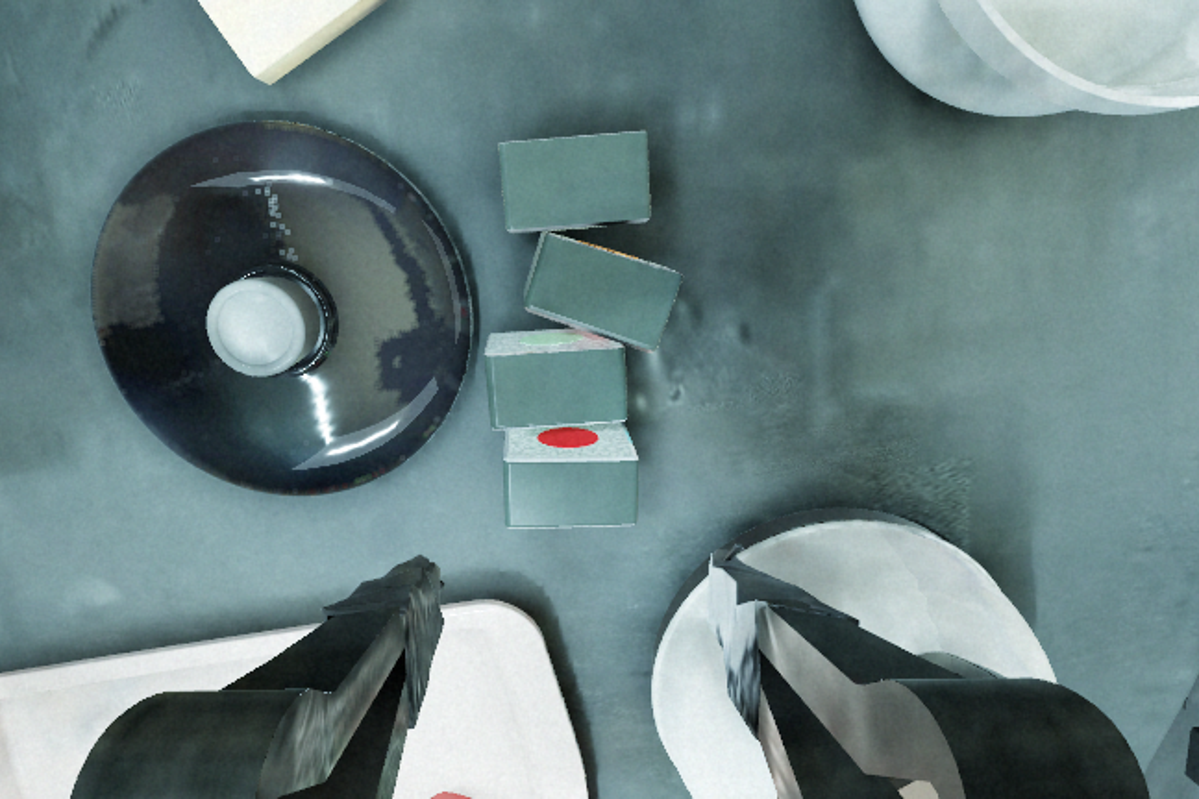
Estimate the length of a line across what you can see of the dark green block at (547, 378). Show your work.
Real span: about 3.7 cm
Endpoints: (486, 382), (625, 373)
Span in the image = sqrt((625 - 486)^2 + (382 - 373)^2) = 139 px
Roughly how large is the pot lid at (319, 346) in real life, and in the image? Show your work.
Real span: about 11.1 cm
Endpoints: (140, 167), (421, 448)
Span in the image = sqrt((421 - 140)^2 + (448 - 167)^2) = 397 px
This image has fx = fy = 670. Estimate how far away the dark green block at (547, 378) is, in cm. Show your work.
Depth = focal length * real span / span in the image = 670 * 3.7 / 139 = 17.8 cm
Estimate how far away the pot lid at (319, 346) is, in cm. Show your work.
Depth = focal length * real span / span in the image = 670 * 11.1 / 397 = 18.7 cm
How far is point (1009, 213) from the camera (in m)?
0.204
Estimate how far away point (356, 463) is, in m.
0.208
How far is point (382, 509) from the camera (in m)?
0.226
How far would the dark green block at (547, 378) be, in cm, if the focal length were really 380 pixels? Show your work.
Depth = focal length * real span / span in the image = 380 * 3.7 / 139 = 10.1 cm
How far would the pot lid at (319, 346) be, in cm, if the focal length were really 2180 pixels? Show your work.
Depth = focal length * real span / span in the image = 2180 * 11.1 / 397 = 61.0 cm
